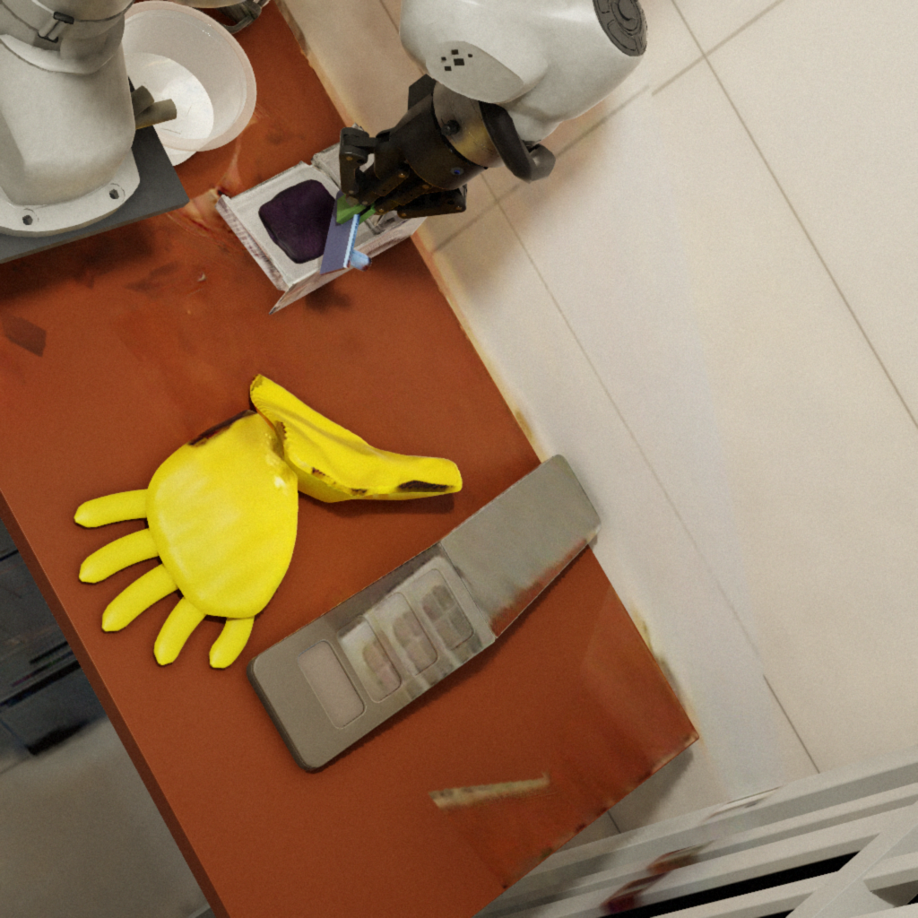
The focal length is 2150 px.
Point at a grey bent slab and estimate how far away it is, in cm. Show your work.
Position in the image: (353, 641)
Edges: (400, 565), (465, 662)
Size in pixels = √((465 − 400)² + (662 − 565)²) = 117 px
True size ≈ 9.8 cm
Depth = focal length × true size / size in pixels = 2150 × 9.8 / 117 = 180.1 cm
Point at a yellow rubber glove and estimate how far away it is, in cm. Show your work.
Position in the image: (239, 523)
Edges: (102, 616), (297, 499)
Size in pixels = √((297 − 102)² + (616 − 499)²) = 227 px
True size ≈ 19.4 cm
Depth = focal length × true size / size in pixels = 2150 × 19.4 / 227 = 183.7 cm
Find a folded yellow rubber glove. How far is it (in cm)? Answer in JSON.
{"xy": [317, 456], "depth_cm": 180.2}
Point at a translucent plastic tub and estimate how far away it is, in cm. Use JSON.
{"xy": [198, 33], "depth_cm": 187.4}
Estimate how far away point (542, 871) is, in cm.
221.5
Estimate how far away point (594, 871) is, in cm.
215.3
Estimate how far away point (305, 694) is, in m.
1.765
